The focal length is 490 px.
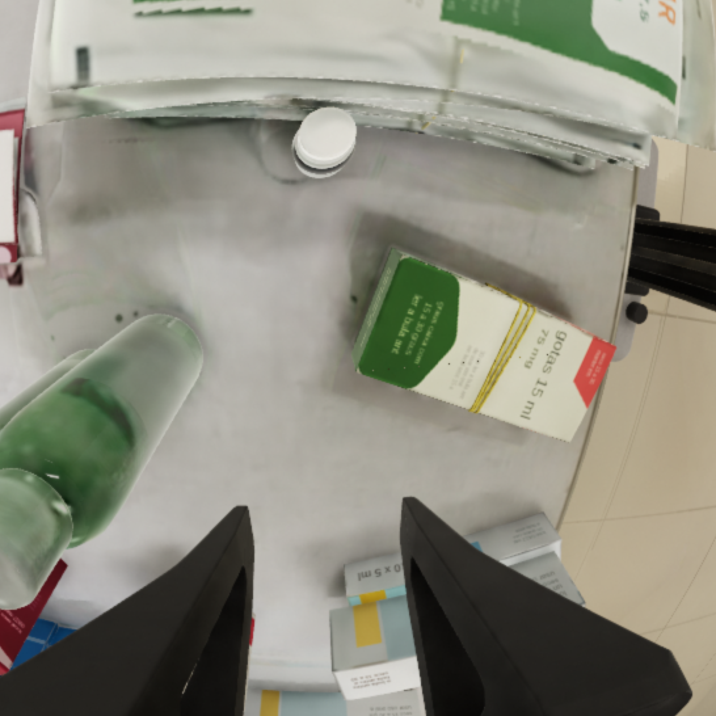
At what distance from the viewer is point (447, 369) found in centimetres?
20.6

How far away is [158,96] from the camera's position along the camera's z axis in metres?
0.14

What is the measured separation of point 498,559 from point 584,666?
246 millimetres

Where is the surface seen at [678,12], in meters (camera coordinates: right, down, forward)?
(0.131, -0.134, 0.132)

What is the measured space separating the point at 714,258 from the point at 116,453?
66.0 cm

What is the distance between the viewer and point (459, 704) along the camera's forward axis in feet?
0.26

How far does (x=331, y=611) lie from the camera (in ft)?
0.88

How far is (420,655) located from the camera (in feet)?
0.30

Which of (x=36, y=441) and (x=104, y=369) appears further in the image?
(x=104, y=369)

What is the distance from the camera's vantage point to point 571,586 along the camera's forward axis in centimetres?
24.0

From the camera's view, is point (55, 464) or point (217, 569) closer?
point (217, 569)

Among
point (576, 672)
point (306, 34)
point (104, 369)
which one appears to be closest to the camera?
point (576, 672)

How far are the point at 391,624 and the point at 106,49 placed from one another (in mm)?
297

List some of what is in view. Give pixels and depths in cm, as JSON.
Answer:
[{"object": "green bottle", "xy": [95, 434], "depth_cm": 12.1}]

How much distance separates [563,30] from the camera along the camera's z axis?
0.435 feet

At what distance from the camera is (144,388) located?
16.0cm

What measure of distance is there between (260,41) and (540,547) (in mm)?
289

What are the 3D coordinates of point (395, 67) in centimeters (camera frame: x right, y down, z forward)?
(1.4, -9.2, 13.8)
